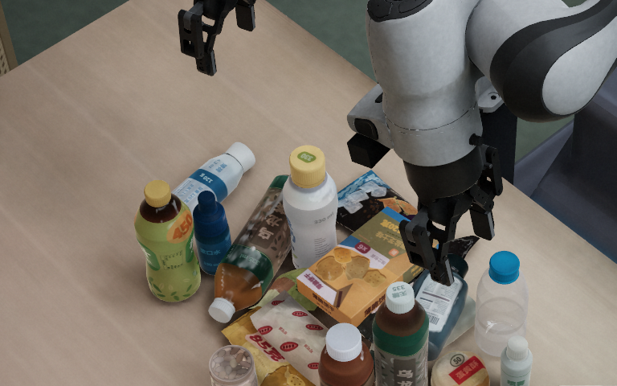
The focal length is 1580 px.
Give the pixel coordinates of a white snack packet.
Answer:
(282,324)

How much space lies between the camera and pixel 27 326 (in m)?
1.967

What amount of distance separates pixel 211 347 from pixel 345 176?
0.318m

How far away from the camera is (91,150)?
2.158 m

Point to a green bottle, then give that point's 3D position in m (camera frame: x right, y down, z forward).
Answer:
(173,246), at (-0.162, 0.064, 1.887)

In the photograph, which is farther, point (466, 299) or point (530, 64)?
point (466, 299)

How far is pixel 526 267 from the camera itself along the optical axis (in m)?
1.983

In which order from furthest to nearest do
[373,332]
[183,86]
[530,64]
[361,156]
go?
[183,86] → [373,332] → [361,156] → [530,64]

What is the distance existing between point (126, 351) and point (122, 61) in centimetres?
51.0

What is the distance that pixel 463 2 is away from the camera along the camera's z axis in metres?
1.413

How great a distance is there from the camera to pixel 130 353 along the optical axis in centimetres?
193.2

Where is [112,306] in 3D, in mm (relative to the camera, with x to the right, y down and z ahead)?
(-245, 142, 1980)

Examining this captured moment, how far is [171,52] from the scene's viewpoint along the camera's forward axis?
2.276 metres

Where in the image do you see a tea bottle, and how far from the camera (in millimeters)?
(405, 355), 1728 millimeters

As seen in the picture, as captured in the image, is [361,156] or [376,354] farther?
[376,354]

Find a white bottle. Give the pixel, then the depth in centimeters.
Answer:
(308,210), 188.2 centimeters

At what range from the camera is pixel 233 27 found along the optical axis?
2.302m

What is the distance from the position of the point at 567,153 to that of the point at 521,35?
934 millimetres

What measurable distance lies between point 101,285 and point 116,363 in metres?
0.125

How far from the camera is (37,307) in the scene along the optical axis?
1.986 meters

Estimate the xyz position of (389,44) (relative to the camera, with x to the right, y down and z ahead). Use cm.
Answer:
(7.1, -13.1, 139.8)
